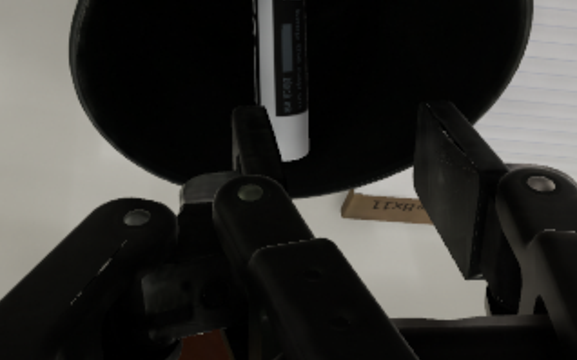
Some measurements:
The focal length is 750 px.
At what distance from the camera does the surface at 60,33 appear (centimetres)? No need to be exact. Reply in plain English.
About 30 cm.

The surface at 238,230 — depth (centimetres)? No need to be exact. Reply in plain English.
11 cm, roughly.

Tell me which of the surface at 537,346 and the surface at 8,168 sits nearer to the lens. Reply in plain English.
Pretty sure it's the surface at 537,346.

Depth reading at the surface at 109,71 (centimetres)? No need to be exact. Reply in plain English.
I'd estimate 24 cm.

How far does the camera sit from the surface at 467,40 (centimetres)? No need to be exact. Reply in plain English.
24 cm, roughly.

